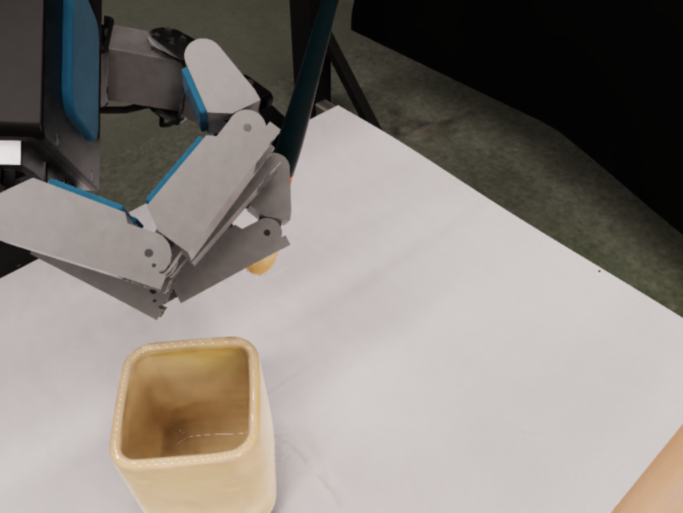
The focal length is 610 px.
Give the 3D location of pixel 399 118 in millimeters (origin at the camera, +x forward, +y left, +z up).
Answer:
(1887, -178, 429)

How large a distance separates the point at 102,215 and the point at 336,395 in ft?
0.993

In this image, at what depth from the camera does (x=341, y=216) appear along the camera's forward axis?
24.00 inches

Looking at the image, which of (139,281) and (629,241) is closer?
(139,281)

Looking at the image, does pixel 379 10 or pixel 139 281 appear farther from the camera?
pixel 379 10

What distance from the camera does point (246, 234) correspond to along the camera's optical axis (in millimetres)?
276

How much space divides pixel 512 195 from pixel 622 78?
443 millimetres

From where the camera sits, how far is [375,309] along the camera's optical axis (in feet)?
1.736

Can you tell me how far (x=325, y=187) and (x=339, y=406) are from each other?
259mm

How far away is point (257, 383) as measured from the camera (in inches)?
13.79

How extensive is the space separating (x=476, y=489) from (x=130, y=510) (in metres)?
0.237

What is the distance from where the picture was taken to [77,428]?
45.1 centimetres

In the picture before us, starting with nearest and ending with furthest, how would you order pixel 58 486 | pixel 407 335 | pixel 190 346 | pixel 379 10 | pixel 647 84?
pixel 190 346 → pixel 58 486 → pixel 407 335 → pixel 647 84 → pixel 379 10

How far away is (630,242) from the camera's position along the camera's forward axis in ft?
5.001

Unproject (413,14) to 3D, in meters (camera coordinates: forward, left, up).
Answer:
(1.662, -0.196, 0.662)

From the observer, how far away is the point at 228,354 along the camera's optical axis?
38.0 centimetres

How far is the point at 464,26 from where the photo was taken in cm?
155.6
